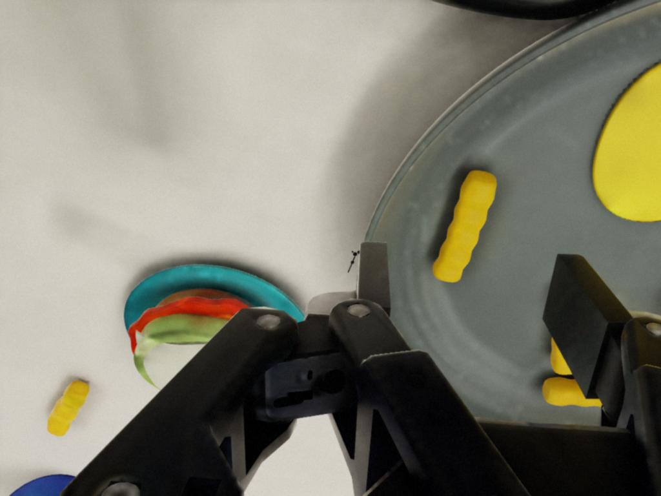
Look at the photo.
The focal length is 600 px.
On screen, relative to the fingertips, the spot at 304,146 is higher.
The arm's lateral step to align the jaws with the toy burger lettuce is 5 inches to the left.
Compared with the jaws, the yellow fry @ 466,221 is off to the right.
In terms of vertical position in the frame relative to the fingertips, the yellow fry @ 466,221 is further up.
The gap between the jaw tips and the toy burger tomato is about 6 inches.
